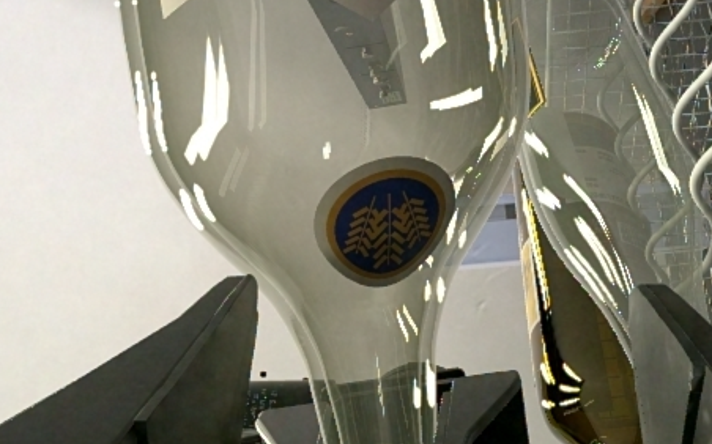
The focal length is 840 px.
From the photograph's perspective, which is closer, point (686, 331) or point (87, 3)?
point (686, 331)

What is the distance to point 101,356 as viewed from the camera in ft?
3.333

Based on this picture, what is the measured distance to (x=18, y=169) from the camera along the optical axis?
1.037m

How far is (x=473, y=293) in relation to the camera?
0.957 m

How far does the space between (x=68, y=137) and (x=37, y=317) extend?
213 mm

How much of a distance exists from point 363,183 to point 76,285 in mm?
928

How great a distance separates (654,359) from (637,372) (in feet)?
0.041

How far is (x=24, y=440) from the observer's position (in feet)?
0.415

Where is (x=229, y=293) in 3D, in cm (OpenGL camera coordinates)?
(-2.6, -1.5, -17.6)

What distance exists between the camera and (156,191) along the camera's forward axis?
3.331 ft

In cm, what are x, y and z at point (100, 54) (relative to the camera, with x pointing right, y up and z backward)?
(-30.1, 20.0, -102.3)

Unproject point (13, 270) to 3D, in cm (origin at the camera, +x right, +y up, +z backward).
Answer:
(-39.9, -5.5, -103.5)

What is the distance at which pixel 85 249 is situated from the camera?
1.025 metres

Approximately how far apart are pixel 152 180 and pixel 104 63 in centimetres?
15.0

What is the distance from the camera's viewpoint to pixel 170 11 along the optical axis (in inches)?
6.14

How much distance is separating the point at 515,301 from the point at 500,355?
63 mm

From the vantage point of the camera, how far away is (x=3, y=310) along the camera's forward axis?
3.395ft

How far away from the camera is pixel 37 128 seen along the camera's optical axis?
3.393ft

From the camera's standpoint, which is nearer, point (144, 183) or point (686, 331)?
point (686, 331)

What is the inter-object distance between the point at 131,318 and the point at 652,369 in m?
0.910
